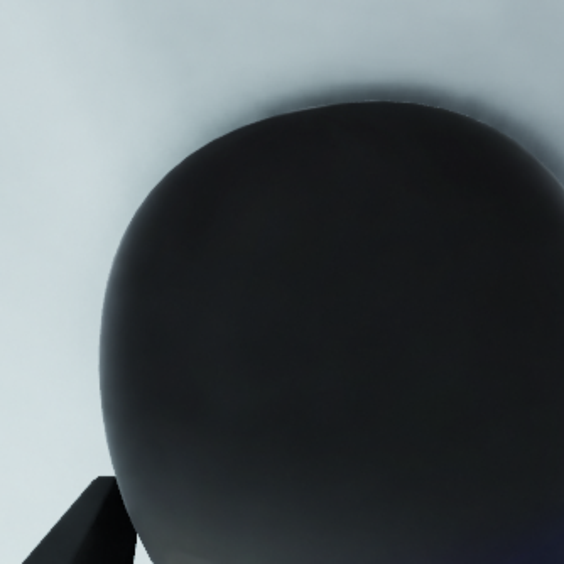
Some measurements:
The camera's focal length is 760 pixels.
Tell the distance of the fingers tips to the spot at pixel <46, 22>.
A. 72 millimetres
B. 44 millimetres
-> A. 72 millimetres
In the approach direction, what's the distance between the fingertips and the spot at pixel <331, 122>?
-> 9 millimetres
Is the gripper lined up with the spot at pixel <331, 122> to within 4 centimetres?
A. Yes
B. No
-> B. No
